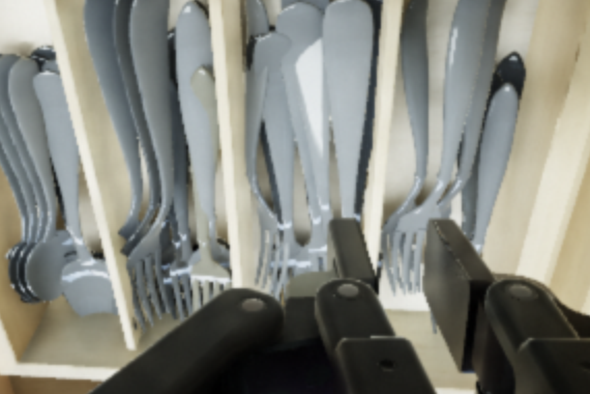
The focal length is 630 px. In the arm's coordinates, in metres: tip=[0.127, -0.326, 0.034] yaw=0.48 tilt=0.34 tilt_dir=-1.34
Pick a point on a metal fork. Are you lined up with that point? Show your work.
Metal fork: at (255, 115)
Spot straight below the gripper: (367, 42)
Gap right in the image ~ -0.048 m
Gap up in the image ~ -0.039 m
Image right, in the arm's axes = (cos(yaw), sin(yaw)) = (cos(0.48), sin(0.48)) = (0.887, 0.462)
Image up, in the arm's axes = (-sin(yaw), cos(yaw)) = (-0.462, 0.887)
Move = gap right * image right + gap up * image up = -0.048 * (0.887, 0.462) + (-0.039) * (-0.462, 0.887) = (-0.025, -0.057) m
Target = tip + move = (0.127, -0.326) + (-0.025, -0.057) = (0.102, -0.383) m
Distance to move = sqrt((-0.025)**2 + (-0.057)**2) = 0.062 m
Lined up (within 0.02 m)? 0.062 >= 0.02, so no
